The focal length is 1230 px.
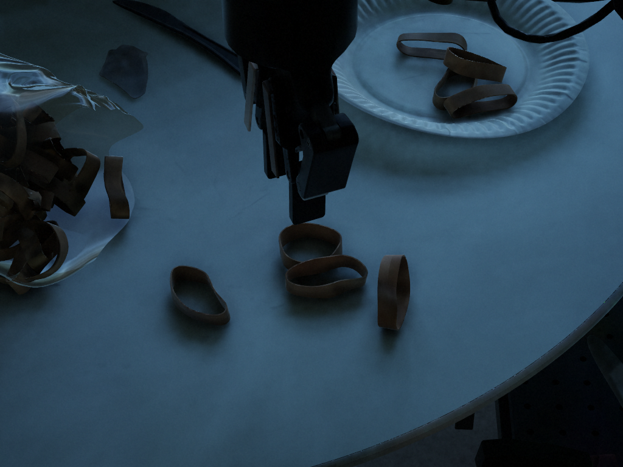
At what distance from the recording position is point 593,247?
2.769 ft

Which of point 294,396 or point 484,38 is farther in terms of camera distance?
point 484,38

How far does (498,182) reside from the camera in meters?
0.892

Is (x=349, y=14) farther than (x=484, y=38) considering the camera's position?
No

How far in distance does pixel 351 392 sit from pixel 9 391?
0.212 metres

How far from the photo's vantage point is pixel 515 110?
0.938m

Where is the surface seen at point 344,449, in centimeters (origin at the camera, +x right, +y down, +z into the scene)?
(2.0, 12.8, 72.7)

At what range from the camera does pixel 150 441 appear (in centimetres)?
73.3

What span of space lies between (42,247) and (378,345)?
0.235 m

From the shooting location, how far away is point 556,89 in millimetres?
946

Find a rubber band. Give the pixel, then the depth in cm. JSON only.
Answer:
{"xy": [421, 36], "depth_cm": 98.7}

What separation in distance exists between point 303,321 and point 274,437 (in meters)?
0.093

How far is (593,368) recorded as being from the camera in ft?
3.333

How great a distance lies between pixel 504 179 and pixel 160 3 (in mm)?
353

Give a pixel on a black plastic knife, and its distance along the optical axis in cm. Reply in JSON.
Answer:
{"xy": [215, 48], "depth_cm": 100.3}

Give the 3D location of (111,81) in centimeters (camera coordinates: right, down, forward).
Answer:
(-15.9, -12.1, 97.7)

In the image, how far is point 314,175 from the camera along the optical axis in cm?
68.7

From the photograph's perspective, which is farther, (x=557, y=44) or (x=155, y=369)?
(x=557, y=44)

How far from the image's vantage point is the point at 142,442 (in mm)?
732
